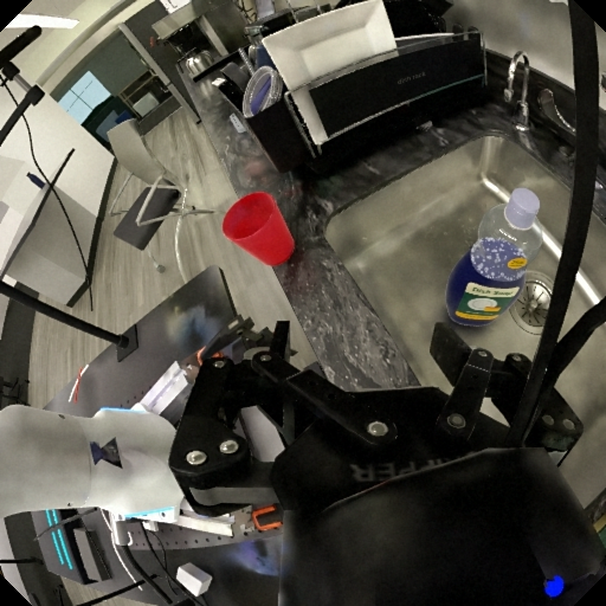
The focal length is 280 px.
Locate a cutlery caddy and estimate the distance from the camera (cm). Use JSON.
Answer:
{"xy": [290, 154], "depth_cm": 38.0}

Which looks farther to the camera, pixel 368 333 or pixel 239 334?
pixel 239 334

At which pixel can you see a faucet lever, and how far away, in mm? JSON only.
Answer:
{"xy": [542, 98], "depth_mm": 237}

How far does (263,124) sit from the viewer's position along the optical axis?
0.323 meters

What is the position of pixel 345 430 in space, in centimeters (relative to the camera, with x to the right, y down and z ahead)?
(1.2, 3.6, 7.3)

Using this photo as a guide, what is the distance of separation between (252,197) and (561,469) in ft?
2.035

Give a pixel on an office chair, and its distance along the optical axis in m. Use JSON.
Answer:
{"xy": [152, 217], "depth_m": 1.305}

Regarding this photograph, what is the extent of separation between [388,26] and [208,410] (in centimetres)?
47.1

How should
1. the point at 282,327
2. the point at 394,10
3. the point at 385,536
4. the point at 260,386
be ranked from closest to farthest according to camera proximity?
the point at 385,536, the point at 260,386, the point at 282,327, the point at 394,10

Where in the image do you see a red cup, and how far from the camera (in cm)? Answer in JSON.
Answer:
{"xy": [274, 246], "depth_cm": 35.0}

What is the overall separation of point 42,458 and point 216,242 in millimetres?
1769

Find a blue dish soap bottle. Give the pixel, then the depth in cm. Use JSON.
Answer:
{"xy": [494, 281], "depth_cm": 26.0}

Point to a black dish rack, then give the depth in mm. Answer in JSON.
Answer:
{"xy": [397, 100], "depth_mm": 337}

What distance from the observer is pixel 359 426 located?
0.071m

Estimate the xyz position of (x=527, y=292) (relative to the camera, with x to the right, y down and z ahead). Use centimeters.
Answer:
(40.5, -1.8, 39.2)

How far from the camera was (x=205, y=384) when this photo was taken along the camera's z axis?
94 millimetres

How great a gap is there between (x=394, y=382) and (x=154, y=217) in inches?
57.14

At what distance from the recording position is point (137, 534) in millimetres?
331

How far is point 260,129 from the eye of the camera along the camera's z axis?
328 mm

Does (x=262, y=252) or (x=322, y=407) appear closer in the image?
(x=322, y=407)

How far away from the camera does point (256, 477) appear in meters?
0.068

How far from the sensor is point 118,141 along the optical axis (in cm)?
118.7

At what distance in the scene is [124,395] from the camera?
473 millimetres
